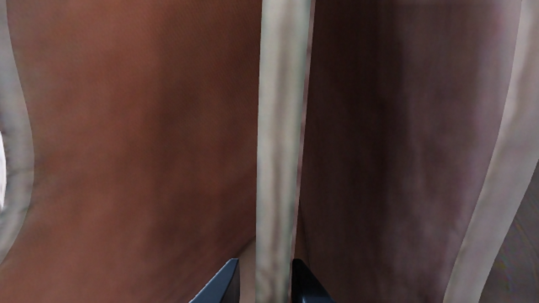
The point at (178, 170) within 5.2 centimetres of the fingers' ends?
No.
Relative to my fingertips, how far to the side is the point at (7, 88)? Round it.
9 centimetres to the left.
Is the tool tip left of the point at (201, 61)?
No.
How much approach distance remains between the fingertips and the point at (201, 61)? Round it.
About 10 centimetres.
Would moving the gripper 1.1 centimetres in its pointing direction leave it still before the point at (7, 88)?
Yes.
